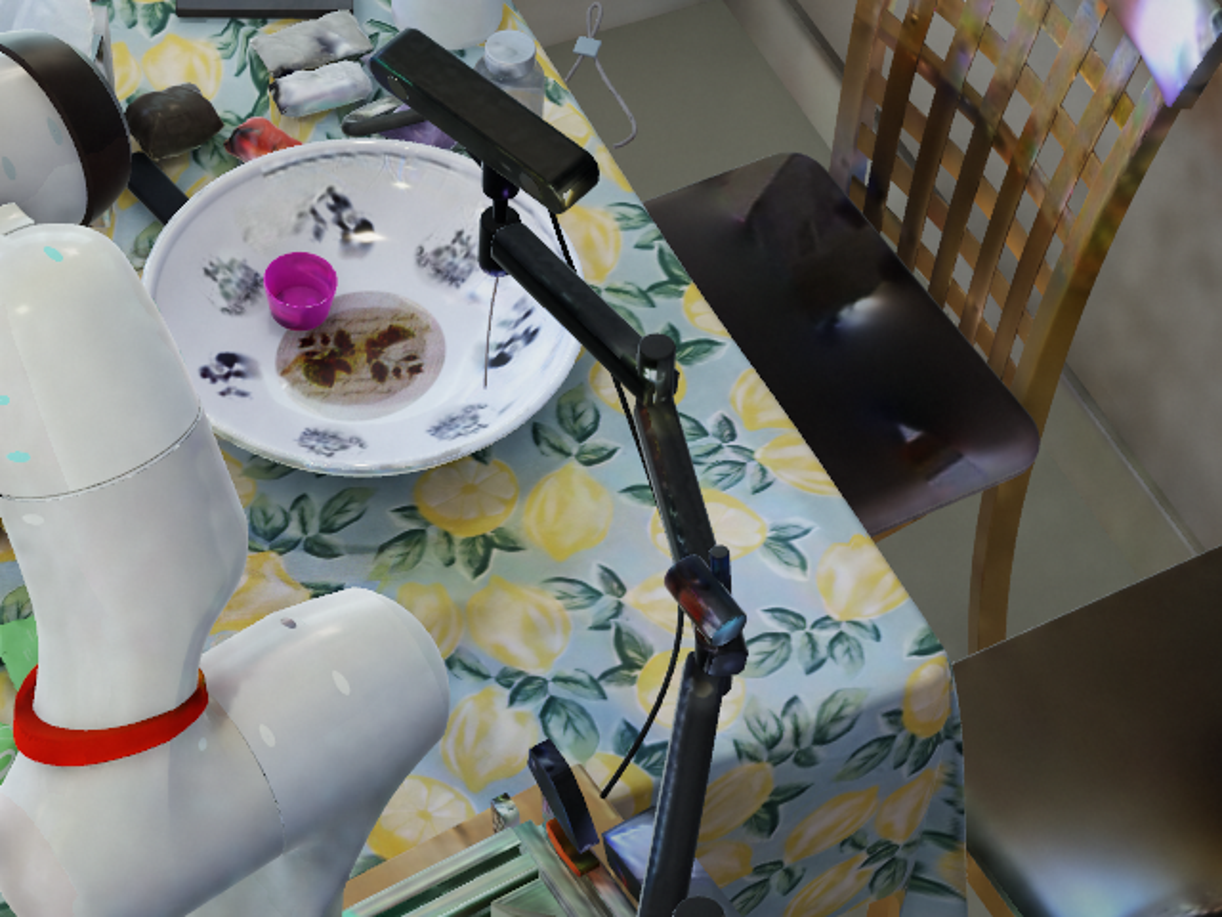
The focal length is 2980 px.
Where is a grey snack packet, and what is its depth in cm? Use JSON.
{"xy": [319, 48], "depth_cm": 249.4}
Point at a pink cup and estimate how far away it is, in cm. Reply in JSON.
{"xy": [296, 287], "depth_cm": 232.1}
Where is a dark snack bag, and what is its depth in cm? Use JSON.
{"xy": [170, 111], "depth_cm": 238.9}
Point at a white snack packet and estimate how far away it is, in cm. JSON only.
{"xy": [342, 88], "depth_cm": 245.6}
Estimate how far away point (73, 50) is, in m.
1.459
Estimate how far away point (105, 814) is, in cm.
144.4
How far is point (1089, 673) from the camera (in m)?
2.466
